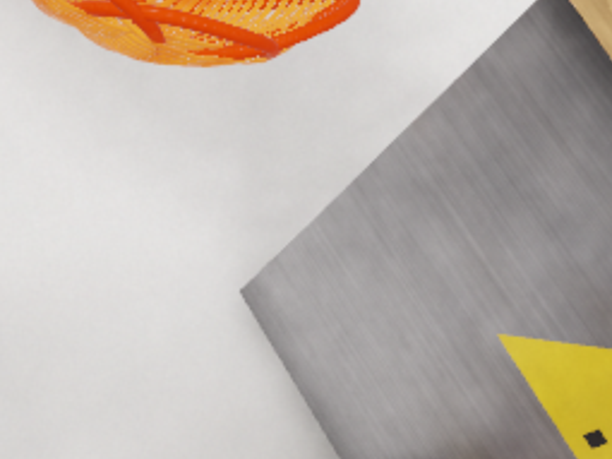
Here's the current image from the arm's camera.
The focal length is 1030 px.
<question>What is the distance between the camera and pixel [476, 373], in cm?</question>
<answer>Somewhere near 19.9cm.</answer>
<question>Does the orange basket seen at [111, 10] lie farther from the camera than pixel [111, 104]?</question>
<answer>No.</answer>
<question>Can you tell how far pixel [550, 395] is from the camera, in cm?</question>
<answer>Roughly 18.7cm.</answer>
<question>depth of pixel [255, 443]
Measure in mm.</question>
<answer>Around 234mm.</answer>
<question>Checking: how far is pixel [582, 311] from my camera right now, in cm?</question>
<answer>17.6cm, roughly.</answer>
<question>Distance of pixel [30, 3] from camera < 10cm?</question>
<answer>No.</answer>
